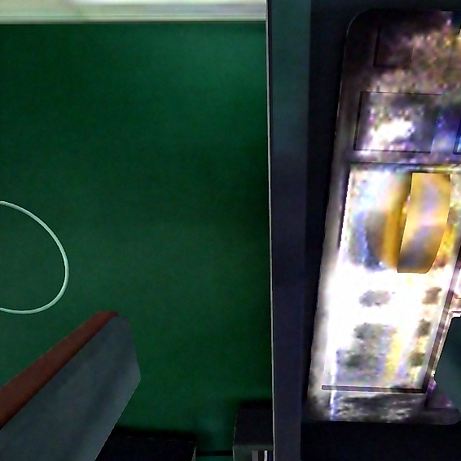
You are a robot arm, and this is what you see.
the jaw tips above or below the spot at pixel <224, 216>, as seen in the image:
Below.
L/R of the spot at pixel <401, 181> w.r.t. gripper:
Right.
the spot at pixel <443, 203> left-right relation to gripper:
Right.
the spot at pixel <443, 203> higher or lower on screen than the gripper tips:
Higher.
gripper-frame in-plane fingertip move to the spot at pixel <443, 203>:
5.6 cm right, 3.1 cm up.
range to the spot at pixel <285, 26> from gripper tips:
8.0 cm.
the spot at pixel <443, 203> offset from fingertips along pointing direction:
2.4 cm.
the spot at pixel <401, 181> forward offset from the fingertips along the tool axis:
3.1 cm.
